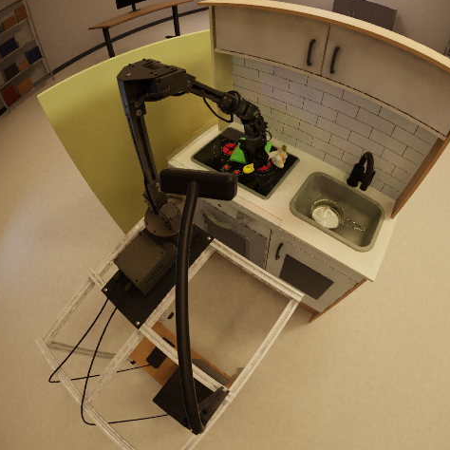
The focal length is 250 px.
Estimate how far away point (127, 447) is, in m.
0.306
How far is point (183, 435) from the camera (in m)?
0.787
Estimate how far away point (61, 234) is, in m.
1.283
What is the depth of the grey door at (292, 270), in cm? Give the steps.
True size ≈ 26.6 cm
Endpoints: (267, 255), (339, 298)
Size in the image = √((339 - 267)² + (298 - 255)²) = 84 px
Depth = focal length × true size / size in the image = 250 × 26.6 / 84 = 79.2 cm
